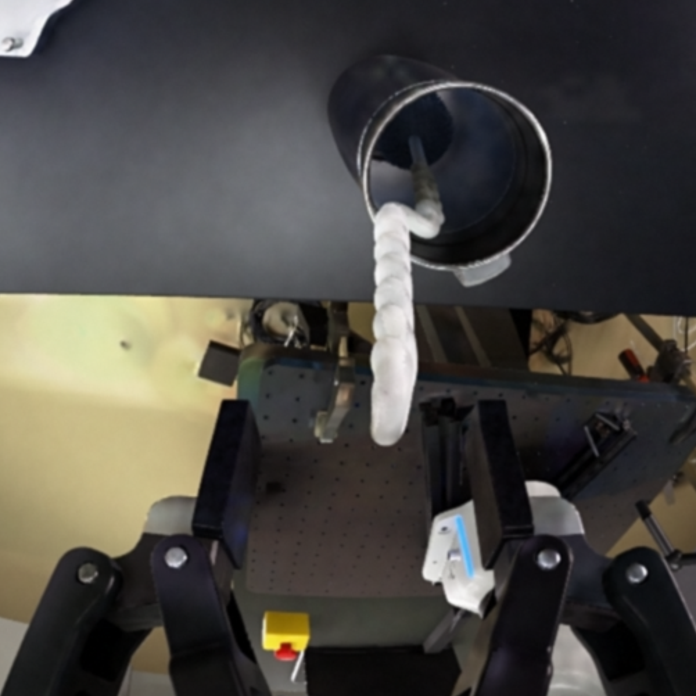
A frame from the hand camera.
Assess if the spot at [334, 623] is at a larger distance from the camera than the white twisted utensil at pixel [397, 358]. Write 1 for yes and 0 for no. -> 1
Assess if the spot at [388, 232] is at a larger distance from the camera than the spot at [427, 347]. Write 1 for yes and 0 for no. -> 0
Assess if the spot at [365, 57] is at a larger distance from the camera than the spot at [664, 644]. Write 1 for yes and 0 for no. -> 1
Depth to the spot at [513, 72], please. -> 362 millimeters
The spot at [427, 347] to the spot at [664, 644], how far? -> 982 millimeters
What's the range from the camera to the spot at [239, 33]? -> 332 millimeters
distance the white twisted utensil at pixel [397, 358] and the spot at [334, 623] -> 897 millimeters
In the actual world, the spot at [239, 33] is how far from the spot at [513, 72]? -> 235 millimeters
